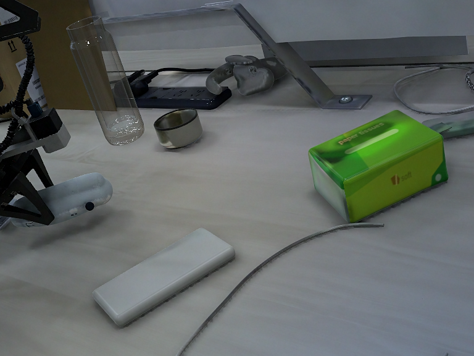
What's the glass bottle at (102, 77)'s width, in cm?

It's about 6.7 cm across.

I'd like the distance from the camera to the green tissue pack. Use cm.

Roughly 68.2 cm from the viewpoint.

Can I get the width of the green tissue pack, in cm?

Probably around 14.5 cm.

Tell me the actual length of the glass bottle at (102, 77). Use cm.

Approximately 21.1 cm.

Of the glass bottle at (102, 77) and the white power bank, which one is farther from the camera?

The more distant is the glass bottle.

